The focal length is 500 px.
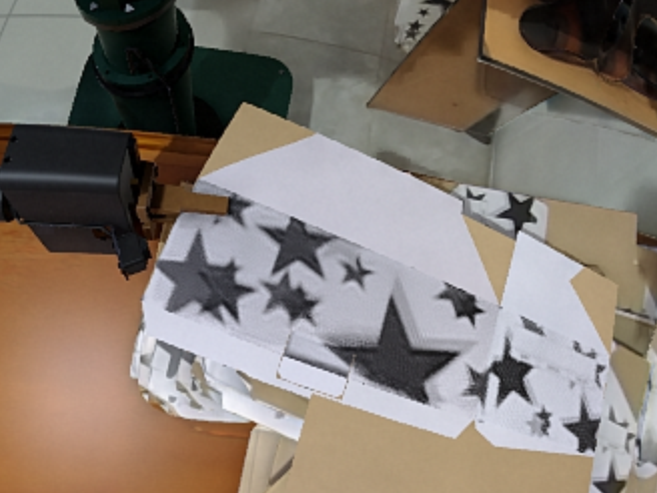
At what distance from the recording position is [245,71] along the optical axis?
1.100 meters

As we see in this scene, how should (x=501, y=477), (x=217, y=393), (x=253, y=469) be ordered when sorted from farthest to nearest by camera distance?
(x=253, y=469), (x=217, y=393), (x=501, y=477)

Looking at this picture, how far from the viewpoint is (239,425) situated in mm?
530

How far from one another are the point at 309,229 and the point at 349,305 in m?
0.068

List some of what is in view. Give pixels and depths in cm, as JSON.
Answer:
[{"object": "black shoe", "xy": [555, 25], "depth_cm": 68.4}]

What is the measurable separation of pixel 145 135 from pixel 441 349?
41.3 centimetres

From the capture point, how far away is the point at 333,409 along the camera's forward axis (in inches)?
13.69

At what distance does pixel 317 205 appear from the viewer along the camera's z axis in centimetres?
40.0

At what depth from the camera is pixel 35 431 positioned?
1.571 feet

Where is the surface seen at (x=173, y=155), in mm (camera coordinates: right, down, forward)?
(-182, -107, 555)

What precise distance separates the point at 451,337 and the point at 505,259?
0.097m

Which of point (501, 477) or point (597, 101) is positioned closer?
point (501, 477)

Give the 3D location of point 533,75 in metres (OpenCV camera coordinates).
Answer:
(0.306, -0.280, 0.703)

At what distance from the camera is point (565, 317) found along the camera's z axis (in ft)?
1.396

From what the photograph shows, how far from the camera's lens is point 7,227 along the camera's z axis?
50.3 centimetres

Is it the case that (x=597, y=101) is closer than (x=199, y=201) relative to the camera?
No

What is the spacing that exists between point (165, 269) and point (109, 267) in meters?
0.212

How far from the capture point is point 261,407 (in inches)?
17.12
